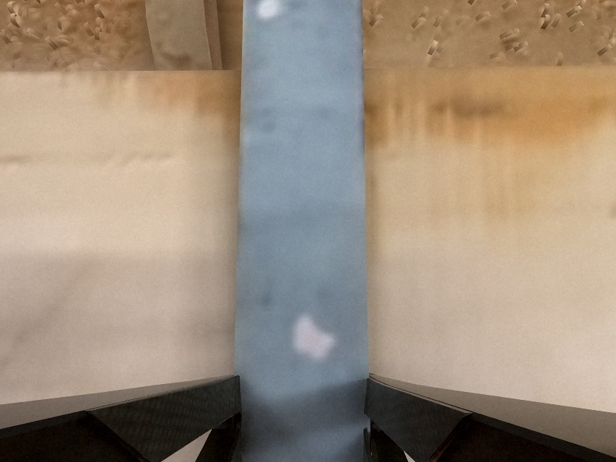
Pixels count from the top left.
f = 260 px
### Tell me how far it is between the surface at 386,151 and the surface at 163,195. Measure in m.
0.087 m

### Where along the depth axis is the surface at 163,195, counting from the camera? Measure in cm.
Depth: 10.2 cm.

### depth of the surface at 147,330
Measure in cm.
Close to 9.9 cm.

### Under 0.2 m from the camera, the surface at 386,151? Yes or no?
yes

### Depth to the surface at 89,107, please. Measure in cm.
10.5 cm.

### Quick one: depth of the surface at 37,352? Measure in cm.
It's 10.0 cm away.

